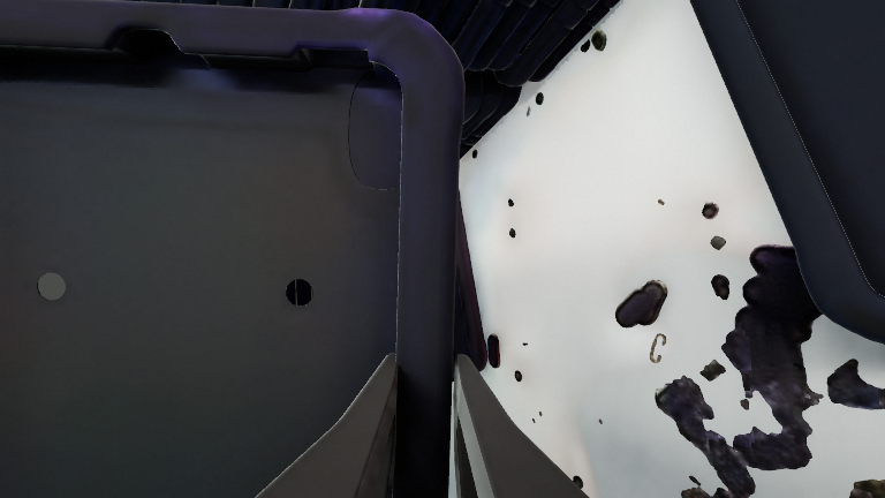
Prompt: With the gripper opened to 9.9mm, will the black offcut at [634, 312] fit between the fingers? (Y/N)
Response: N

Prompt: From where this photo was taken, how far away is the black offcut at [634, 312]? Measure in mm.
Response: The estimated depth of the black offcut at [634, 312] from the camera is 244mm.

